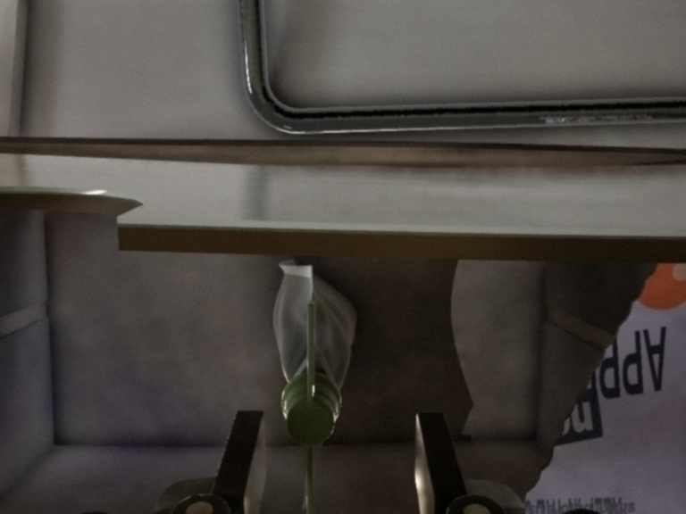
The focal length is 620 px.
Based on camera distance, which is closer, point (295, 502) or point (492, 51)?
point (295, 502)

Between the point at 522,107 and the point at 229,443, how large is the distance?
205 mm

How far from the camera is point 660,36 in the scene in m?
0.292

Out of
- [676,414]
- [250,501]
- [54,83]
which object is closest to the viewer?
[250,501]

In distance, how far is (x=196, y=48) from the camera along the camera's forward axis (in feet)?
0.941

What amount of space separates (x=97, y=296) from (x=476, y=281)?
0.181 metres

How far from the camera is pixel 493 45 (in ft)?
0.952

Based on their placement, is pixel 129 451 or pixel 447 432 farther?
pixel 129 451

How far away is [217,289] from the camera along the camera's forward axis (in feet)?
0.975

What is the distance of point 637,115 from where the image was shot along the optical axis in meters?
0.284

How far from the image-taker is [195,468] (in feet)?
0.928

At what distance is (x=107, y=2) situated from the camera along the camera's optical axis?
0.930 feet

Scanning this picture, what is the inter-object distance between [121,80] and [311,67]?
8.8 cm

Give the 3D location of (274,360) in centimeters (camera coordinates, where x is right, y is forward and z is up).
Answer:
(-3.3, 30.2, -5.0)

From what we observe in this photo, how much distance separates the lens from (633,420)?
0.561 feet

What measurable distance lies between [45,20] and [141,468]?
0.684 feet

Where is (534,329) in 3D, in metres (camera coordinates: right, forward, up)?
(0.094, 0.306, -0.036)
